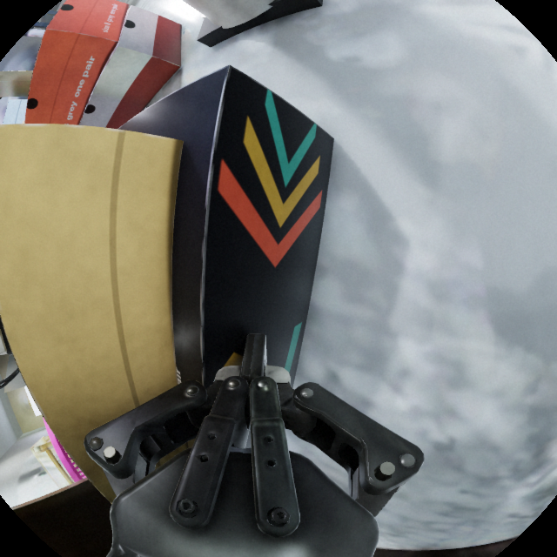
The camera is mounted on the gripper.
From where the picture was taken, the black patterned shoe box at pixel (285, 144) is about 0.121 m away.
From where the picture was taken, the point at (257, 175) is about 0.110 m away.
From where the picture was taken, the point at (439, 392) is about 0.148 m away.
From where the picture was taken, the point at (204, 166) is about 0.089 m away.
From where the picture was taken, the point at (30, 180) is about 0.047 m away.
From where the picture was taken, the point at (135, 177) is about 0.083 m away.
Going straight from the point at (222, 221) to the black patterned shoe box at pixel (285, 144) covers 0.060 m.
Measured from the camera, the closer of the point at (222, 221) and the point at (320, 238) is the point at (222, 221).
